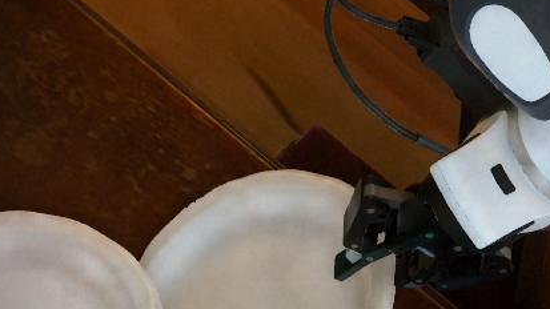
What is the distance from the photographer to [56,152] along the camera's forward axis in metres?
1.75

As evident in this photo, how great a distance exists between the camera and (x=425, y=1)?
75.44 inches

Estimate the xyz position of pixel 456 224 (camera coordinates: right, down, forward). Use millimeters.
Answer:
(123, 47, 1442)

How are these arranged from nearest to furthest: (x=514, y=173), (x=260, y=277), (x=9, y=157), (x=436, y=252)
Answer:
(x=514, y=173), (x=436, y=252), (x=260, y=277), (x=9, y=157)

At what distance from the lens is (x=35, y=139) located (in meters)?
1.75

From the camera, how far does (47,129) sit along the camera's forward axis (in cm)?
175.5

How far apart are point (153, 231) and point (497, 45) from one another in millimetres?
466

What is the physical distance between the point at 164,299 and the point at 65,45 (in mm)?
248

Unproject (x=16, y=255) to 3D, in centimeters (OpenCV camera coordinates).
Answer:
(-20.2, 7.9, 167.5)

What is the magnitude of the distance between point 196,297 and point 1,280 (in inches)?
5.99

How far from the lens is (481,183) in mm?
1369

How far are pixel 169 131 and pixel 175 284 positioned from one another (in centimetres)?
14.0

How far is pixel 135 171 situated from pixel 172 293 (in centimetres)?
11.6

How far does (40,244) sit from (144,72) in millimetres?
189

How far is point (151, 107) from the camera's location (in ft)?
5.78

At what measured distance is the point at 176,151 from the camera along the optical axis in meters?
1.74

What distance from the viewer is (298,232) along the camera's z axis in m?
1.64

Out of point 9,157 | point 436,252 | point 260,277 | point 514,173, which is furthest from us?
point 9,157

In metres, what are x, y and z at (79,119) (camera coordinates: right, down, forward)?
(-0.161, -0.029, 1.759)

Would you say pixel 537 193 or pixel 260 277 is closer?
pixel 537 193

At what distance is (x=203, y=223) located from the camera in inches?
66.23
